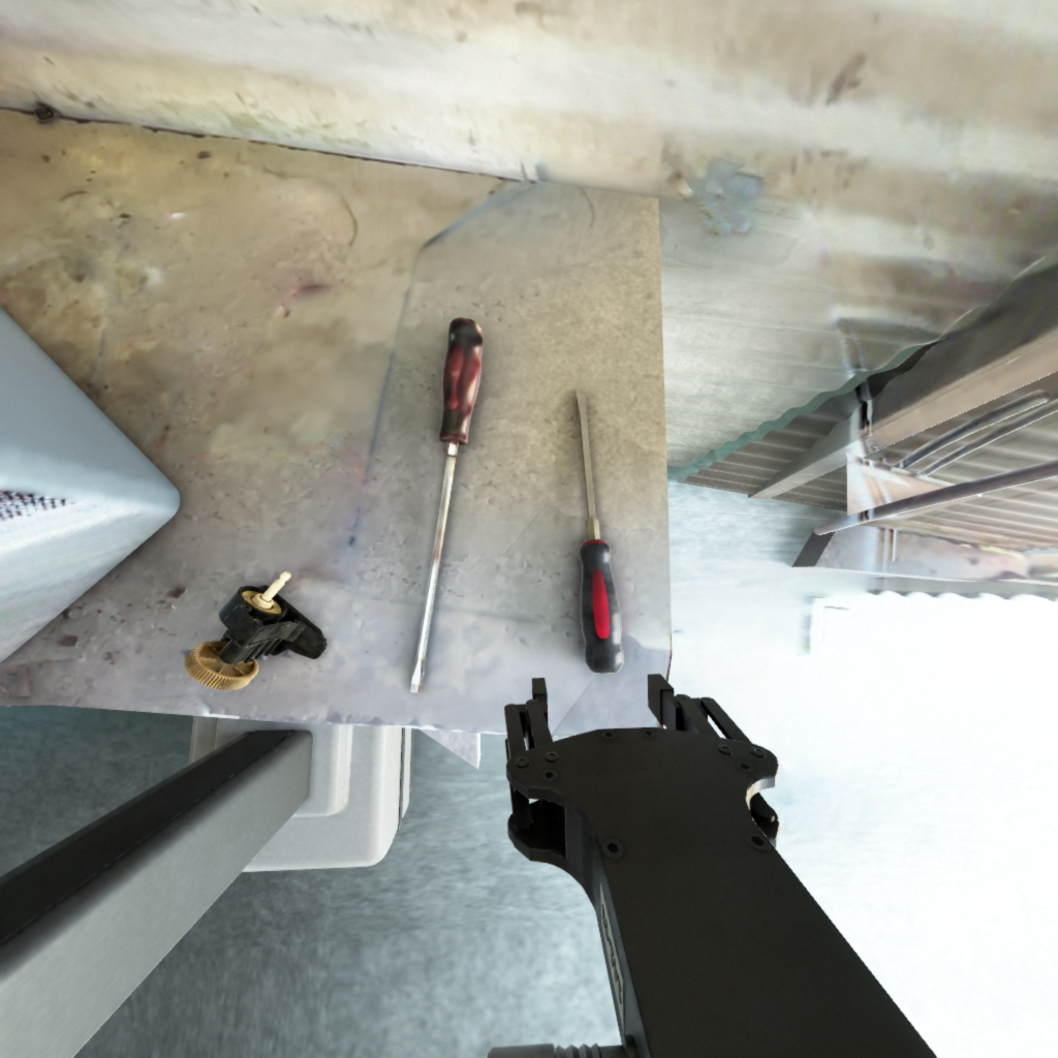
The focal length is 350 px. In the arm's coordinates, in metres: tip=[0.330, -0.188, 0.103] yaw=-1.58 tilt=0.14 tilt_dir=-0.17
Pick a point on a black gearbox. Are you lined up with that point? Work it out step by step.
Black gearbox: at (248, 635)
Going straight down, the gripper lands at: (566, 648)
Gap right in the image ≈ -0.223 m
Gap up in the image ≈ 0.028 m
Image right, in the arm's axes = (cos(yaw), sin(yaw)) = (cos(-1.58), sin(-1.58)) = (-0.009, -1.000)
Image up, in the arm's axes = (-sin(yaw), cos(yaw)) = (1.000, -0.009)
Move = gap right × image right + gap up × image up = -0.223 × (-0.009, -1.000) + 0.028 × (1.000, -0.009) = (0.030, 0.223) m
New position = tip + move = (0.330, -0.188) + (0.030, 0.223) = (0.360, 0.035) m
Length of the move = √(0.030² + 0.223²) = 0.225 m
Lined up (within 0.02 m)? 0.225 ≥ 0.02, so no
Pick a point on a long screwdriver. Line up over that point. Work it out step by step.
Long screwdriver: at (463, 339)
Going straight down, the gripper lands at: (566, 648)
Gap right in the image ≈ -0.079 m
Gap up in the image ≈ 0.256 m
Image right, in the arm's axes = (cos(yaw), sin(yaw)) = (cos(-1.58), sin(-1.58)) = (-0.009, -1.000)
Image up, in the arm's axes = (-sin(yaw), cos(yaw)) = (1.000, -0.009)
Move = gap right × image right + gap up × image up = -0.079 × (-0.009, -1.000) + 0.256 × (1.000, -0.009) = (0.257, 0.077) m
New position = tip + move = (0.330, -0.188) + (0.257, 0.077) = (0.587, -0.111) m
Length of the move = √(0.257² + 0.077²) = 0.268 m
Lined up before moving (within 0.02 m)? 0.268 ≥ 0.02, so no
